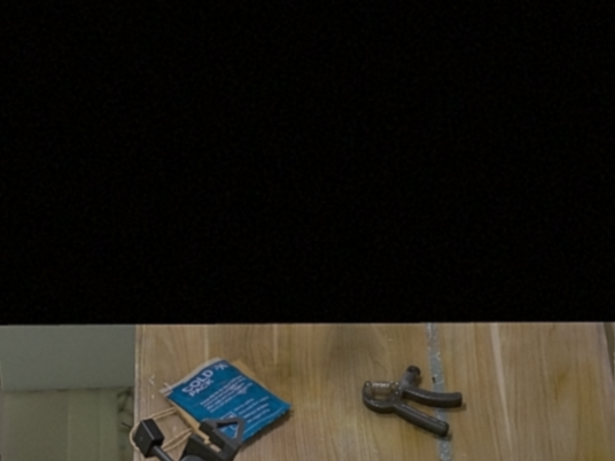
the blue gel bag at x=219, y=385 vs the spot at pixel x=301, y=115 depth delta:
1.87 metres
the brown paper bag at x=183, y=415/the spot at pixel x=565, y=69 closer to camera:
The spot at pixel x=565, y=69
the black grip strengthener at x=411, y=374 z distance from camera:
3.86 metres
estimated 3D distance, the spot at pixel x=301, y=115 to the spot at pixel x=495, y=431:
1.90 metres
